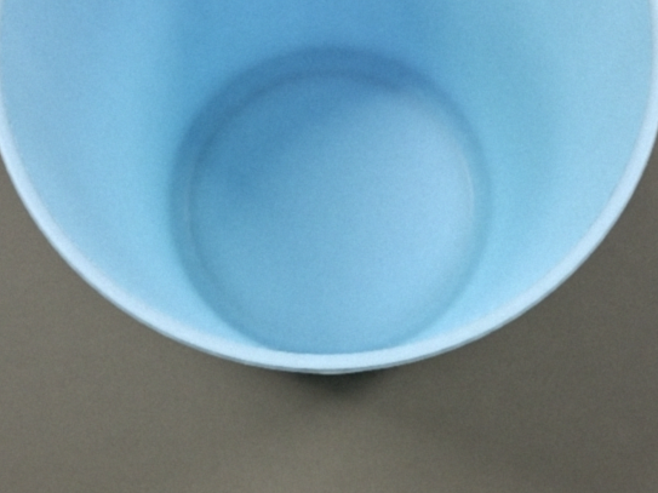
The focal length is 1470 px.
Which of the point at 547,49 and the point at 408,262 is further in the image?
the point at 408,262

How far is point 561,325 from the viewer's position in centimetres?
23.9

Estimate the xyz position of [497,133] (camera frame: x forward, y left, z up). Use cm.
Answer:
(22.7, -2.6, 1.7)

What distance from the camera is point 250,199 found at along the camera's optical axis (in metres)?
0.239

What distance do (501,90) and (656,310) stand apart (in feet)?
0.158

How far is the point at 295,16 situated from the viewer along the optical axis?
0.231 metres

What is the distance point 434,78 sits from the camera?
0.238 m

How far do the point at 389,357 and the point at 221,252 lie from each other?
0.289 feet

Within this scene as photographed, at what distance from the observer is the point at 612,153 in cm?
16.8

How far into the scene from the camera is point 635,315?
0.239 meters

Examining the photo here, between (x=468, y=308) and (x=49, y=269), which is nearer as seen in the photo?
(x=468, y=308)

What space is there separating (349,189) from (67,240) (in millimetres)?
89

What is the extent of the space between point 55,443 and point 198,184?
48mm

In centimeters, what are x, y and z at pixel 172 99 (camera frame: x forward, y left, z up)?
(22.7, 2.4, 2.3)

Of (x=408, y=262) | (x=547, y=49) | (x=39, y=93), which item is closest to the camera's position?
(x=39, y=93)

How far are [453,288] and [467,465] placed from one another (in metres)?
0.028

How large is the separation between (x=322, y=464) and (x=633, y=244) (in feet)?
0.205

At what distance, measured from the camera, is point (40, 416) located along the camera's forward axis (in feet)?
0.774

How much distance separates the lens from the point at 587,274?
24.1 centimetres

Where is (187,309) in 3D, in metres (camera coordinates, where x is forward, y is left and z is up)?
(0.197, 0.019, -0.008)

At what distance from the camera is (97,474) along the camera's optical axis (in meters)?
0.234

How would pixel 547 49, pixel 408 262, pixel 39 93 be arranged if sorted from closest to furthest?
1. pixel 39 93
2. pixel 547 49
3. pixel 408 262
